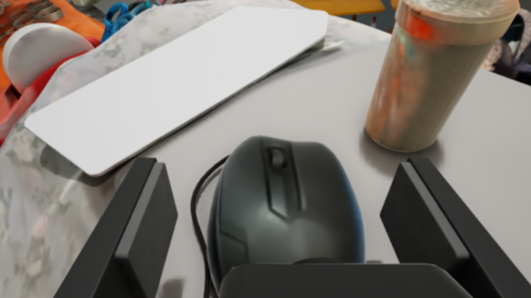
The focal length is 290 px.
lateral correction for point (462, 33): right by 0.070 m
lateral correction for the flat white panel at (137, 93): left by 0.096 m
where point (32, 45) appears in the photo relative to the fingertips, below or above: above
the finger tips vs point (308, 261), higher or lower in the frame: higher
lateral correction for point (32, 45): left by 0.217 m
